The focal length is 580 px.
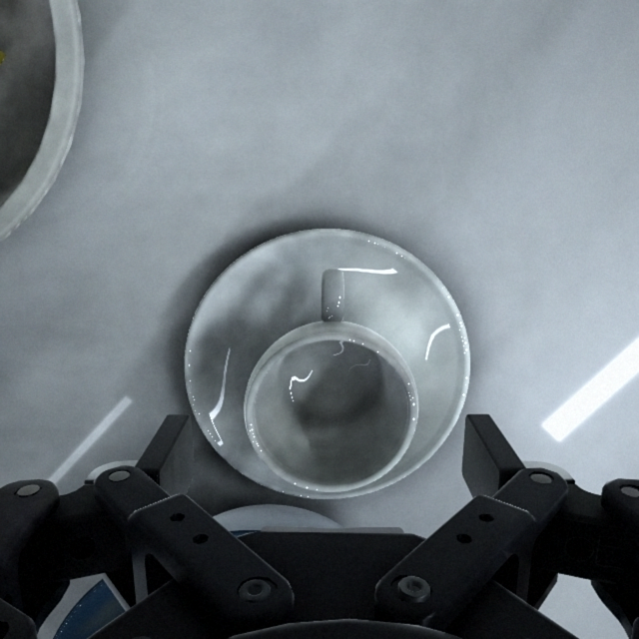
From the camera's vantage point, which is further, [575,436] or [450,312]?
[575,436]

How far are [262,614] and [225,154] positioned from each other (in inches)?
7.68

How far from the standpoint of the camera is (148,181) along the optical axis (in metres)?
0.247

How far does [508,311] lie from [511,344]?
0.63 inches

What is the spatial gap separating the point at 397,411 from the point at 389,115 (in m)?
0.121

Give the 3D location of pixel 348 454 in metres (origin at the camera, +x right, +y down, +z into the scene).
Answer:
(0.012, 0.055, 0.238)

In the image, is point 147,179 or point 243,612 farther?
point 147,179

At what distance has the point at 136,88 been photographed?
0.239 metres

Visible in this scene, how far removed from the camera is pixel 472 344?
0.264 meters

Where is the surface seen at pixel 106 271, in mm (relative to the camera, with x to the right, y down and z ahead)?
(-94, -21, 257)

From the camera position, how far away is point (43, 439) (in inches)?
10.88

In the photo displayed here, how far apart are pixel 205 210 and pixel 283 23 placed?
0.266 feet

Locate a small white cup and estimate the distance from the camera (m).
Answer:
[314,381], 0.258 m

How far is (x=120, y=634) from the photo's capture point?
0.093 meters

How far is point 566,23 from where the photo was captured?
0.232 metres

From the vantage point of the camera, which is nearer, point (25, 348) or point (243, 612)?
point (243, 612)

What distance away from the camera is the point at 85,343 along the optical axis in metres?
0.265

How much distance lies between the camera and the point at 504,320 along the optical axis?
26.1 centimetres
